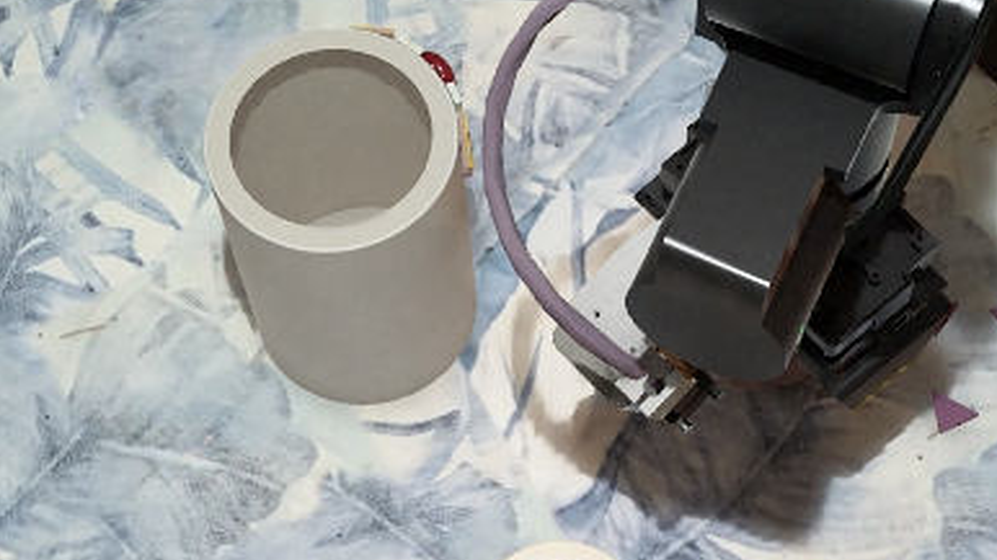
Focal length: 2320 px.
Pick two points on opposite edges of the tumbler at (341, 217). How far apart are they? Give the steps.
True span ≈ 9.1 cm
Endpoints: (233, 245), (464, 187)
Apparent span = sqrt((464 - 233)^2 + (245 - 187)^2) = 238 px
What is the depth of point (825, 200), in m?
0.741
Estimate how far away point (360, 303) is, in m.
0.896
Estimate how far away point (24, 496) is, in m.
0.976
